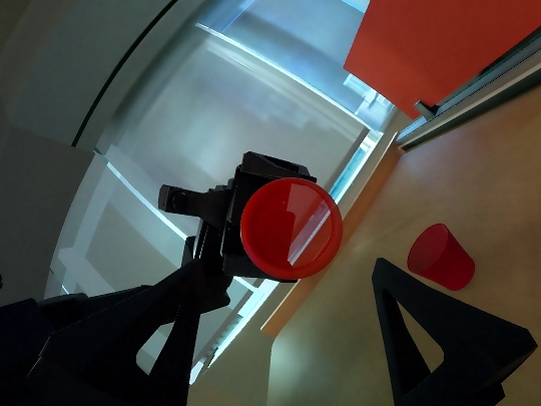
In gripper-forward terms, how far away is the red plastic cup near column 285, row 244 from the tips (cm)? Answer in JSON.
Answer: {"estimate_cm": 2.0}
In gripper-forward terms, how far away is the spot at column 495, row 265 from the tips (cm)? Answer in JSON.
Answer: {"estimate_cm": 7.9}
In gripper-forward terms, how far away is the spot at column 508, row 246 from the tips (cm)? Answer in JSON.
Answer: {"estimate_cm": 8.4}
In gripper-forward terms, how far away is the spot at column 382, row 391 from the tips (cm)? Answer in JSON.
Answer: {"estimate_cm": 1.5}
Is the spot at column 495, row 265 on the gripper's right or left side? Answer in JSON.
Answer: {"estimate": "right"}
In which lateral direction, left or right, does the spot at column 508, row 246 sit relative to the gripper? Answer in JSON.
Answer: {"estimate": "right"}
